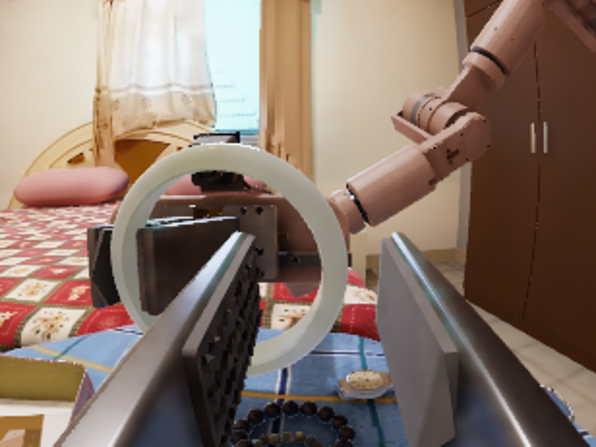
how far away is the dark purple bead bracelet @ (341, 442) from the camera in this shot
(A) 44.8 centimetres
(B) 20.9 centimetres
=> (B) 20.9 centimetres
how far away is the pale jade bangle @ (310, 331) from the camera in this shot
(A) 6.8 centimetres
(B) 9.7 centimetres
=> (B) 9.7 centimetres
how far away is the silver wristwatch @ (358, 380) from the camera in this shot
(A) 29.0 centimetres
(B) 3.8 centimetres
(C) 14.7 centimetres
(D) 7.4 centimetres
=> (A) 29.0 centimetres
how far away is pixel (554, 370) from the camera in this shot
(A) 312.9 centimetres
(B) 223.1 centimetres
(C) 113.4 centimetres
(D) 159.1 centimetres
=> (C) 113.4 centimetres
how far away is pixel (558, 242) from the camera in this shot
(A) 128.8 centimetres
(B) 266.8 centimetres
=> (A) 128.8 centimetres
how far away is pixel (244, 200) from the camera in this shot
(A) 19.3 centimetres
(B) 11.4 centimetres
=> (A) 19.3 centimetres
